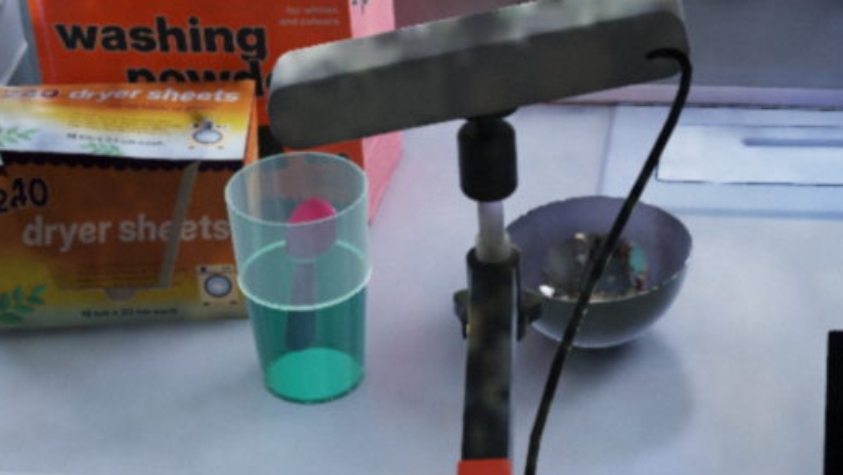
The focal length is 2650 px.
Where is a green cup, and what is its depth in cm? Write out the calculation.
Position in the image: (323, 315)
Edge pixels: (295, 152), (304, 404)
Span in the image = √((304 - 295)² + (404 - 152)²) = 252 px
True span ≈ 15.6 cm
Distance = focal length × true span / span in the image = 2650 × 15.6 / 252 = 164.0 cm
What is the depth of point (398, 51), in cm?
109.4
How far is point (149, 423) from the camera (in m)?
1.64
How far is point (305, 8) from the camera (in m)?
1.74
